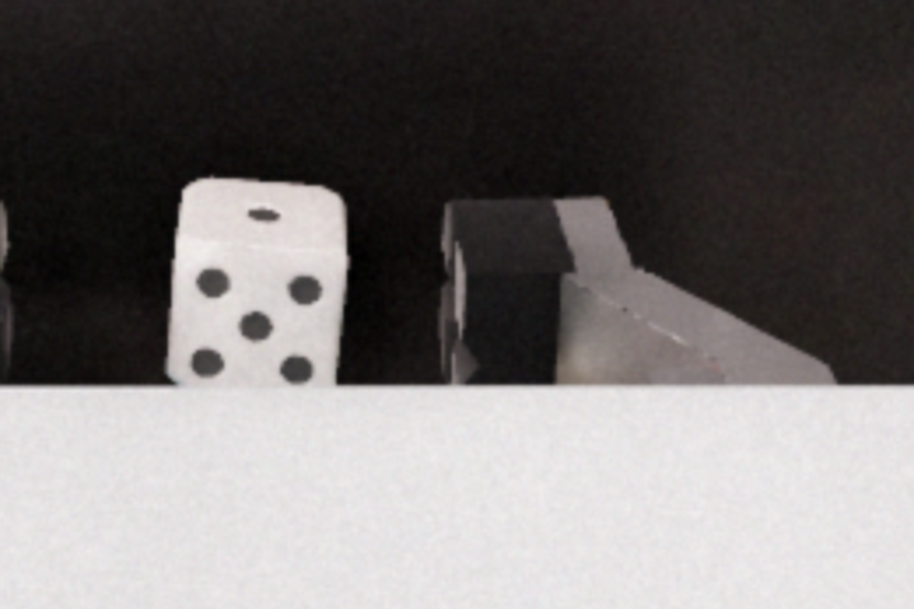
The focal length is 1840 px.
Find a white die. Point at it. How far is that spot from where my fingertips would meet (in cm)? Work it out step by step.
Where the fingertips would meet: pixel (225, 266), depth ≈ 17.4 cm
White die: pixel (232, 281), depth ≈ 16.7 cm
Ahead = object depth - fingertip depth = 16.7 - 17.4 = -0.7 cm
Right of the fingertips ≈ 0.1 cm
Down from the fingertips ≈ 0.0 cm
Distance = √(ahead² + right² + down²) = √((-0.7)² + 0.1² + 0.0²) = 0.7 cm
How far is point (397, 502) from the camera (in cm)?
10.9
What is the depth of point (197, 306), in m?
0.168
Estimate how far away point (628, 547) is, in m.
0.105
